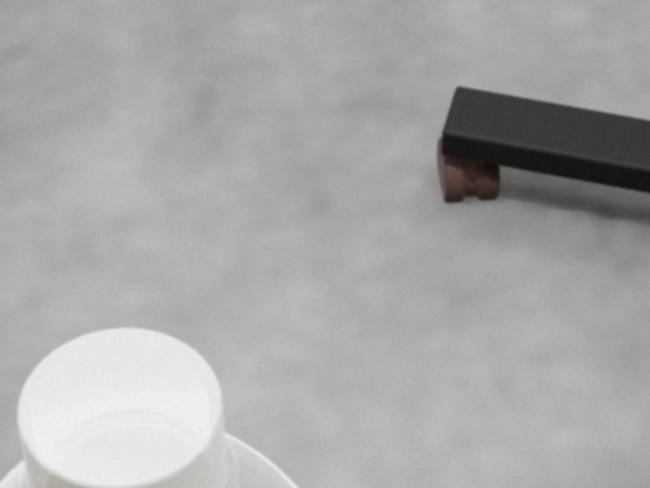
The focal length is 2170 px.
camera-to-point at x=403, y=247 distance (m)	1.86
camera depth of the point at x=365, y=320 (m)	1.81
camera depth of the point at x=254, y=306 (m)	1.82
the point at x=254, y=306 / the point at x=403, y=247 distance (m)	0.14
